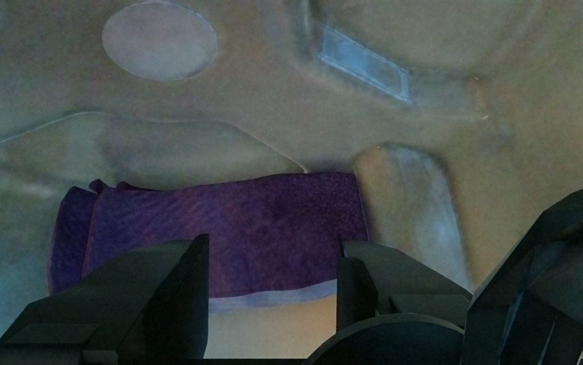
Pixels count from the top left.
(1) distance from camera to the surface at [316, 5]?
Solution: 14.3 cm
(2) distance from camera to the surface at [503, 29]?
Solution: 15.7 cm
(3) distance from camera to the surface at [456, 246]?
Solution: 17.4 cm
(4) distance from camera to the surface at [189, 42]?
Solution: 13.0 cm
